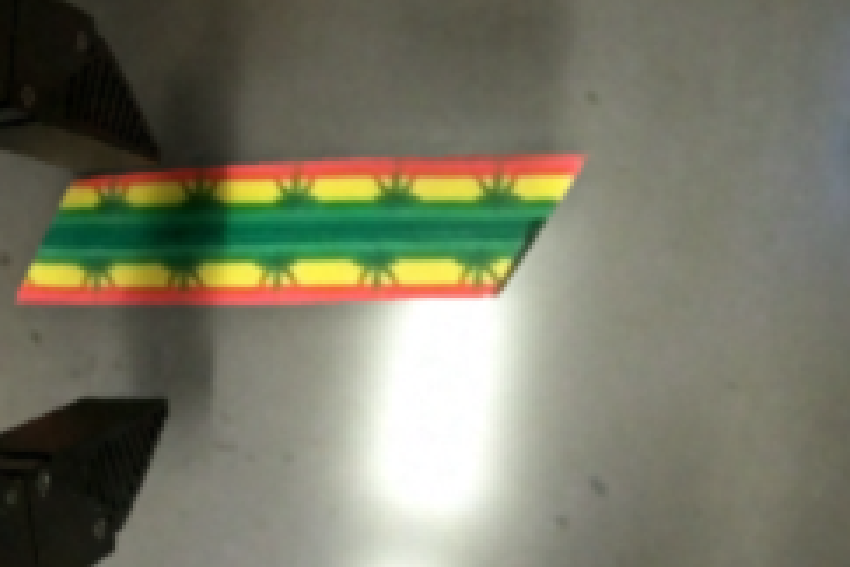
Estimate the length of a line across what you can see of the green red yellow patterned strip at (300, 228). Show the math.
True span ≈ 4.6 cm
Edge pixels: (298, 161), (303, 300)
Span in the image = √((303 - 298)² + (300 - 161)²) = 139 px
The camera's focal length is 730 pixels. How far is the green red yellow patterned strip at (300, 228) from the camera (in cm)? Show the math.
Depth = focal length · true span / span in the image = 730 · 4.6 / 139 = 24.2 cm
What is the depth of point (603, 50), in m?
0.23
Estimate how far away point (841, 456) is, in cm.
23.5
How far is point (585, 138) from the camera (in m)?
0.23
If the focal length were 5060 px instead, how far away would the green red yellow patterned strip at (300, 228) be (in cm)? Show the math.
Depth = focal length · true span / span in the image = 5060 · 4.6 / 139 = 167.5 cm
